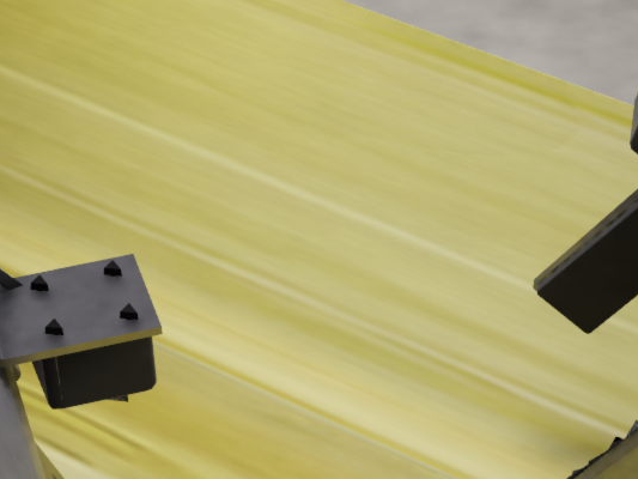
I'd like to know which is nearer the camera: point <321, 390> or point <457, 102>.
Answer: point <321, 390>
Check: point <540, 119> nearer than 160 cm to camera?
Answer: yes
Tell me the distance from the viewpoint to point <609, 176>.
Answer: approx. 80.5 cm
